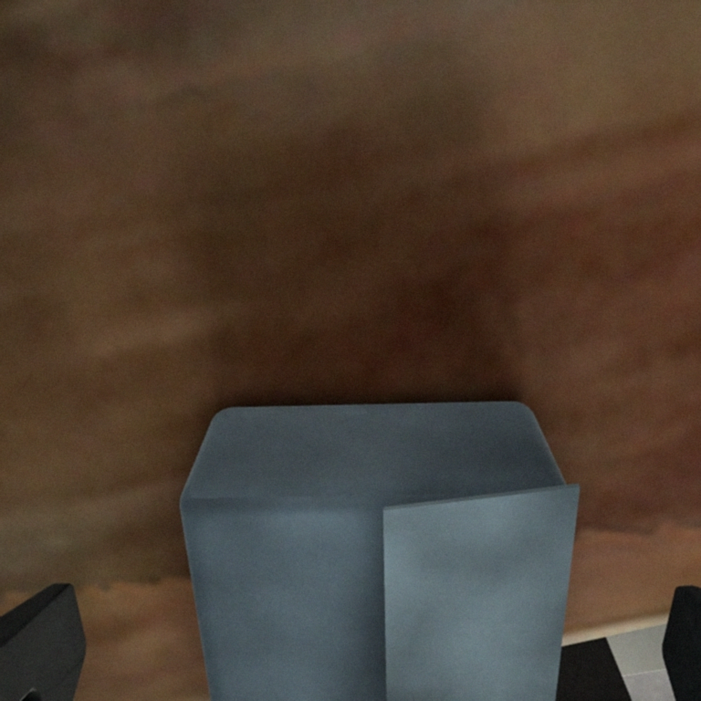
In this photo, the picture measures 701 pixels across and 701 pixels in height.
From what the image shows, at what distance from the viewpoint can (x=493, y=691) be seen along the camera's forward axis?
0.099 m

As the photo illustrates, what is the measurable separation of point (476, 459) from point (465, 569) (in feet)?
0.047

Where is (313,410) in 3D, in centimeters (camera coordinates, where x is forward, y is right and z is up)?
(10.9, -0.6, -0.9)

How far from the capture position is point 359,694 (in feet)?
0.334

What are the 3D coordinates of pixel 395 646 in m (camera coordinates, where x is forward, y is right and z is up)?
(0.093, 0.006, -0.039)

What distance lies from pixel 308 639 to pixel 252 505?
0.92 inches

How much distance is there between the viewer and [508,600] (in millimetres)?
92

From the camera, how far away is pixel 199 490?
90 millimetres

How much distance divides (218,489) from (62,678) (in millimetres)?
41

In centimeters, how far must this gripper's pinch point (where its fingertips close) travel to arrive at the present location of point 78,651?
4.6

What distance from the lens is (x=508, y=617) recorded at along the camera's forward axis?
93mm

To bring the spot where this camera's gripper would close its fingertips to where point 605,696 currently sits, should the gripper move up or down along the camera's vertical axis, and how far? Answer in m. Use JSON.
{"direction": "down", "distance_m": 0.184}

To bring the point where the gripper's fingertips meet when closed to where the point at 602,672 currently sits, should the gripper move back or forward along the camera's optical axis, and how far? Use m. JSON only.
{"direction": "forward", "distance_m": 0.361}

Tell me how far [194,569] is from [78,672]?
3.2 centimetres

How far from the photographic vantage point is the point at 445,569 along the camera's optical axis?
0.089 m

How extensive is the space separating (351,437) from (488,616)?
30 millimetres

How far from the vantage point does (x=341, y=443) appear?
9.9cm

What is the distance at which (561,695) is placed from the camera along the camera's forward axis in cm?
46.0

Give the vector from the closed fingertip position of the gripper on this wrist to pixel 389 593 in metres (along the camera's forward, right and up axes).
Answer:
(-0.019, 0.002, 0.010)

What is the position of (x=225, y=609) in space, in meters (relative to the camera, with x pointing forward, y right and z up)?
(0.096, -0.017, -0.036)

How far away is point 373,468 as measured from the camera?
93mm
